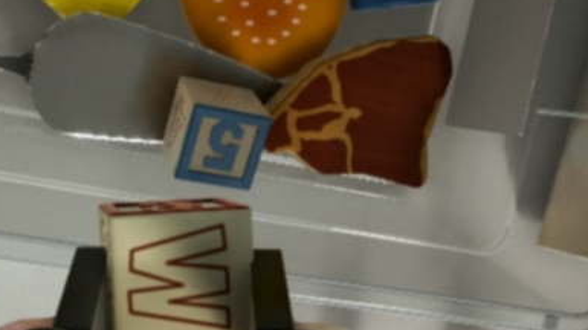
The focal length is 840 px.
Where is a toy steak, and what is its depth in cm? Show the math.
Position in the image: (336, 124)
Endpoints: (345, 173), (365, 40)
Span in the image = sqrt((365 - 345)^2 + (173 - 40)^2) = 134 px
Real span: about 5.3 cm
Distance from the camera = focal length * real span / span in the image = 840 * 5.3 / 134 = 33.2 cm
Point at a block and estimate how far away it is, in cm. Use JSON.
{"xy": [164, 265], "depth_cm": 17.1}
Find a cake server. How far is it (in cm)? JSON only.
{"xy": [96, 51], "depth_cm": 30.9}
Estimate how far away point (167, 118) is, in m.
0.327
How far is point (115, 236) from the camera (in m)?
0.169
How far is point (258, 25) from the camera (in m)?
0.320
